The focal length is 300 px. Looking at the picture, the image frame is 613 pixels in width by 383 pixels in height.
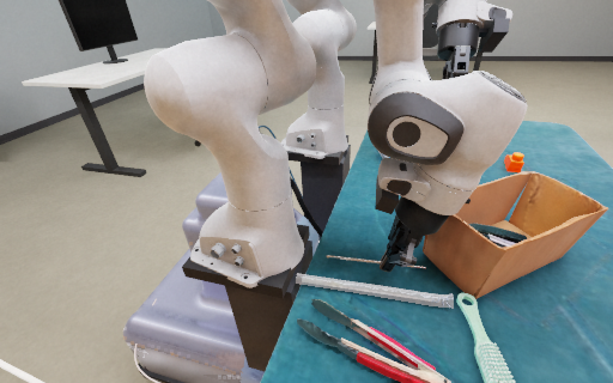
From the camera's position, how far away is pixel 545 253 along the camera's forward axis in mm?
514

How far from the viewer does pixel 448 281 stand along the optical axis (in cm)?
54.8

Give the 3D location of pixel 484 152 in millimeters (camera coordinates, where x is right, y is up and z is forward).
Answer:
(214, 47, 366)

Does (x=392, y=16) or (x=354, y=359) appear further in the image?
(x=354, y=359)

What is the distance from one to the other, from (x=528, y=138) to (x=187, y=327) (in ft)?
4.07

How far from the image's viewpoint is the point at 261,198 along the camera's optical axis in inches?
18.64

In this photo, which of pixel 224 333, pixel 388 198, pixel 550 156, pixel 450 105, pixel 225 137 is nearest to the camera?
pixel 450 105

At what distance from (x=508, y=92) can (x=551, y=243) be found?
306mm

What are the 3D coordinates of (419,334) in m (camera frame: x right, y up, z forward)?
(0.175, -0.221, 0.468)

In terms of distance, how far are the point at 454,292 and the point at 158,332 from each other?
0.79 metres

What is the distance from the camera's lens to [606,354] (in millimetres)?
431

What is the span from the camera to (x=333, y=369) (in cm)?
43.2

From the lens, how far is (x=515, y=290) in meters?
0.53

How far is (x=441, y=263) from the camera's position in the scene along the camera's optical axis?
564 mm

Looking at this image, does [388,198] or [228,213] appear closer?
[388,198]

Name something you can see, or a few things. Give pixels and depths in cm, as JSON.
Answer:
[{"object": "long thin strip", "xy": [302, 280], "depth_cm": 55.6}, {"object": "light green brush", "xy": [497, 375], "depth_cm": 39.8}, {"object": "cardboard box", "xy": [475, 267], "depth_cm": 48.6}]

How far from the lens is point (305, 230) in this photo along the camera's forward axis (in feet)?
2.12

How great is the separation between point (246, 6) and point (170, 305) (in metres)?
0.90
